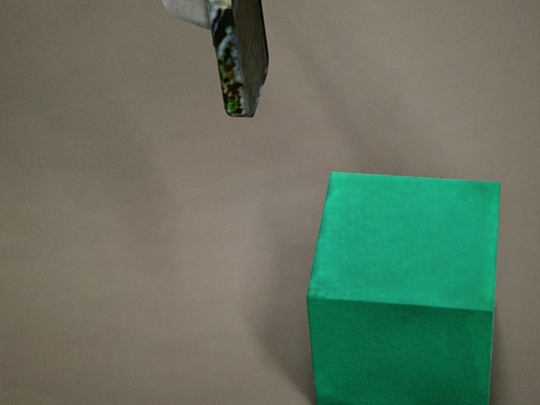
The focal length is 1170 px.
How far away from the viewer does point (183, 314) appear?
1.228 feet

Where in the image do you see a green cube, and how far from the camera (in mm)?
(413,275), 310 mm

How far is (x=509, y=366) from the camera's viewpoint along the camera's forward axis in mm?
348

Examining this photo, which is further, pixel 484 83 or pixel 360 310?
pixel 484 83

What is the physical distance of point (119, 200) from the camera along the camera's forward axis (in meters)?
0.415

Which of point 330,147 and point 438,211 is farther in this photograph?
point 330,147

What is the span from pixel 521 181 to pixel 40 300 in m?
0.167

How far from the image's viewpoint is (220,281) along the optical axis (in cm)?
38.3

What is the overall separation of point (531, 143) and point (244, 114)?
162mm

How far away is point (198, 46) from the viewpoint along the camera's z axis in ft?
1.560

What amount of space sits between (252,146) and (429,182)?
0.109 meters

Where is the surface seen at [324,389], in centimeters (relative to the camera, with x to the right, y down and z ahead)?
(1.5, 5.4, 33.6)

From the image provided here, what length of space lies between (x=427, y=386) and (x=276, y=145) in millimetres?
132

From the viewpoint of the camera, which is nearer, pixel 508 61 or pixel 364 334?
pixel 364 334

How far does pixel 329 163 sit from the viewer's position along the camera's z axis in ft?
1.373

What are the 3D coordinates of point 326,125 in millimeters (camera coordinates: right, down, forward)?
(21, -29, 433)

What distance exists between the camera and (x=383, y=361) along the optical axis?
1.054ft

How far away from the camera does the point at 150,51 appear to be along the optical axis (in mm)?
476
